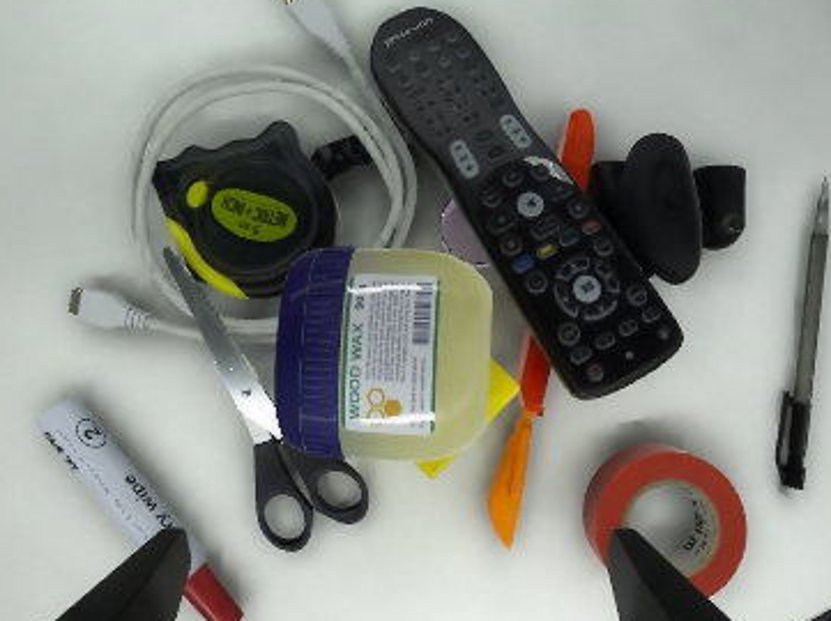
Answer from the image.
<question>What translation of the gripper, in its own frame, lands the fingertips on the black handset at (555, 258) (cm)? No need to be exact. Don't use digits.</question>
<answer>Right: six centimetres, up: two centimetres and forward: twelve centimetres</answer>
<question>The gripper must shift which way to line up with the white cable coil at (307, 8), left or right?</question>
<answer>Left</answer>
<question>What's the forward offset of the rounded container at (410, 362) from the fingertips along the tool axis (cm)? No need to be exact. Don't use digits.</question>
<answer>Six centimetres</answer>
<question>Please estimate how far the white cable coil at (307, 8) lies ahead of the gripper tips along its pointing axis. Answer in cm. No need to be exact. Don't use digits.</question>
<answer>Twenty centimetres</answer>
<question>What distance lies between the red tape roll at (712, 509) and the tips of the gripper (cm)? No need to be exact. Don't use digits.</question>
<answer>Nineteen centimetres</answer>
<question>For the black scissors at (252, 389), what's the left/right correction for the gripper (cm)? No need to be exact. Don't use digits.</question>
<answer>Left: seven centimetres</answer>
